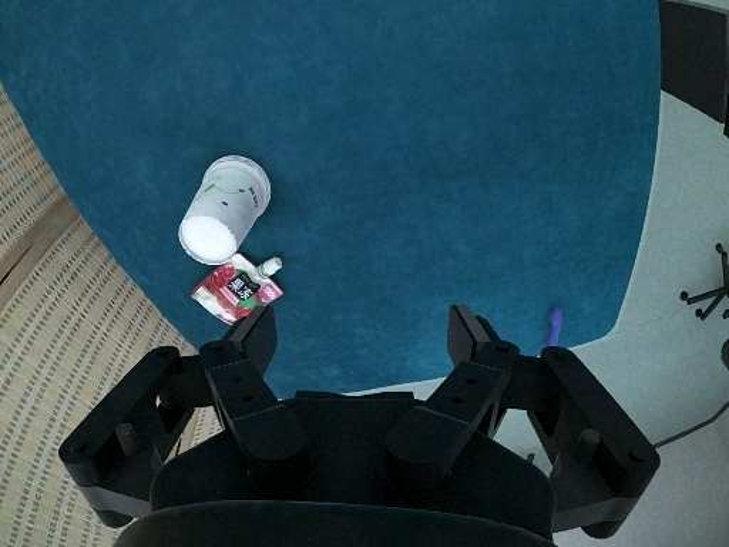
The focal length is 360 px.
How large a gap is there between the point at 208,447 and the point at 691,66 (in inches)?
22.93

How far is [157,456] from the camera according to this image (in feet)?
0.232

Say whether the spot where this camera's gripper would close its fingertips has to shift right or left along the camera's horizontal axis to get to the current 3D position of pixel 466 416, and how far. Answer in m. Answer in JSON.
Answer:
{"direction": "right", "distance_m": 0.023}

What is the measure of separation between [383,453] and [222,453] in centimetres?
3.4

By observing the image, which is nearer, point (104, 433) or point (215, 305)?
point (104, 433)

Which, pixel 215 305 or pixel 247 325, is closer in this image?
pixel 247 325

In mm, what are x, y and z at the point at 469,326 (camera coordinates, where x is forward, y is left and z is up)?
(125, -38, -19)

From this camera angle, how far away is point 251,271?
41.4cm

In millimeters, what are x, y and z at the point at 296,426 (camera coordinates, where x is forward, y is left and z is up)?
(63, 13, -29)

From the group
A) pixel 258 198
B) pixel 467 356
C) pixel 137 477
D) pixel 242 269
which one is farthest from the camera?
pixel 242 269

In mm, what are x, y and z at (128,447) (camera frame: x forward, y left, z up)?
(65, 57, -42)

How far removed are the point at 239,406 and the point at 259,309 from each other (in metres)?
0.073

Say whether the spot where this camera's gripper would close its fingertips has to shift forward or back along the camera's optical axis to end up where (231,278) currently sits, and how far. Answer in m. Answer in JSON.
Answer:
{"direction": "forward", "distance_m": 0.259}

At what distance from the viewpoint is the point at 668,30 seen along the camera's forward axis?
10.74 inches

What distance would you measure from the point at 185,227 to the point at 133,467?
0.250 m

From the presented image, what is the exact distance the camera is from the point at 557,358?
97 millimetres

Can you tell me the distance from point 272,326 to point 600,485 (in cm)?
13.2

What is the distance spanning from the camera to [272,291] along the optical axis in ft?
1.430

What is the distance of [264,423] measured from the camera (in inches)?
2.51

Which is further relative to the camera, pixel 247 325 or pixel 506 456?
pixel 247 325

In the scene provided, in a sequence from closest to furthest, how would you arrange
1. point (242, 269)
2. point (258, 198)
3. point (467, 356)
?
point (467, 356) < point (258, 198) < point (242, 269)

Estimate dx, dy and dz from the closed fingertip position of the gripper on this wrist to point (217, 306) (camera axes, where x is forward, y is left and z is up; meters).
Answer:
(0.279, 0.190, -0.021)

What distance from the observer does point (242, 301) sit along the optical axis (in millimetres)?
434

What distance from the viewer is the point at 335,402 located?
84mm

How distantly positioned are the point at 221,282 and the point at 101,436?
373mm

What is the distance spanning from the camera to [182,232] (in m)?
0.280

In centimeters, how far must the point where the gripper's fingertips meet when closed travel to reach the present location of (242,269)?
29.6
